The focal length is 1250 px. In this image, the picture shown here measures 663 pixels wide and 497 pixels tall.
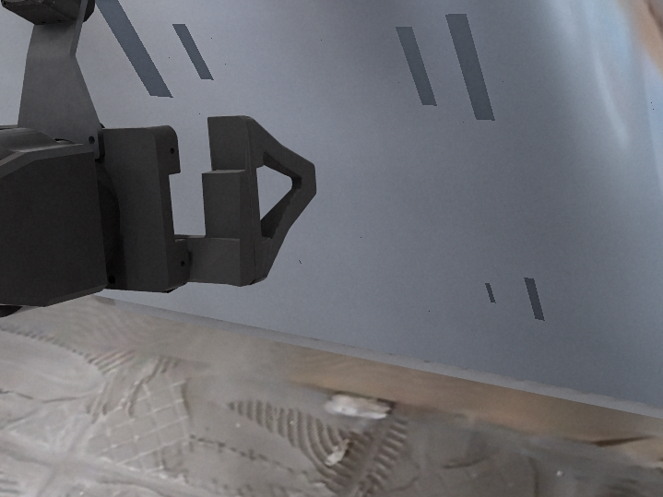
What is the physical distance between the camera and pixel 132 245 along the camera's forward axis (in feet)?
1.625

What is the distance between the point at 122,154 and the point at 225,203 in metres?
0.045

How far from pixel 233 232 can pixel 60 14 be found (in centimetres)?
11.0

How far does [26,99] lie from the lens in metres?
0.511

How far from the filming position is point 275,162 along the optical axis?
526 mm

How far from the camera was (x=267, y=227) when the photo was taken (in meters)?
0.524

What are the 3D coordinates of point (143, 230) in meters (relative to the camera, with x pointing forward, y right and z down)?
(0.490, -0.074, -0.007)

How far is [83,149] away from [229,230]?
0.066m

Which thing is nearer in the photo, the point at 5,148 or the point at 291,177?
the point at 5,148

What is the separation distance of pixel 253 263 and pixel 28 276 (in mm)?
92

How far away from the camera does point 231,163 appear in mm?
497

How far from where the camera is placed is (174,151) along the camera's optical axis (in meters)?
0.488

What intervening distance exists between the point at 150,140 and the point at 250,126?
0.040m

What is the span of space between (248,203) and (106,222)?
0.185 ft

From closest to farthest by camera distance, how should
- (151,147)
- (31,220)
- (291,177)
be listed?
(31,220), (151,147), (291,177)

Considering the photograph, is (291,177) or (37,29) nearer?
(37,29)

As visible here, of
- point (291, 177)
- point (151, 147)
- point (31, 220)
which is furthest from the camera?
point (291, 177)

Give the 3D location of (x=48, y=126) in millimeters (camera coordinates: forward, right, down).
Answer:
(506, -115, -49)

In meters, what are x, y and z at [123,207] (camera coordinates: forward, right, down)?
(0.495, -0.083, -0.016)

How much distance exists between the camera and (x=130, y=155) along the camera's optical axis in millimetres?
487

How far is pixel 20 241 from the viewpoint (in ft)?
1.451

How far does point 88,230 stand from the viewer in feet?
1.539
